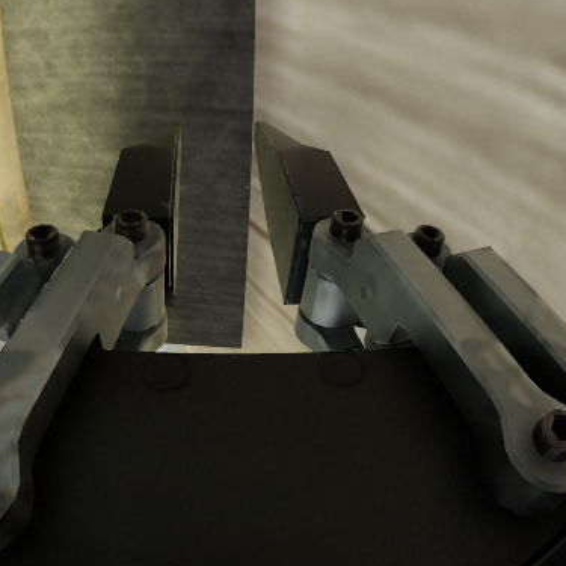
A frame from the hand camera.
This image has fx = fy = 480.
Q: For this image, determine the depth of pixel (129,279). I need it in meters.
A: 0.061
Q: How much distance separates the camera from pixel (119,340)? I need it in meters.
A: 0.074
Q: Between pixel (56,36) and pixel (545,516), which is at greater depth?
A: pixel (56,36)
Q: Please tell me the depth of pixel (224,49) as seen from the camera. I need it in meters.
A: 0.116
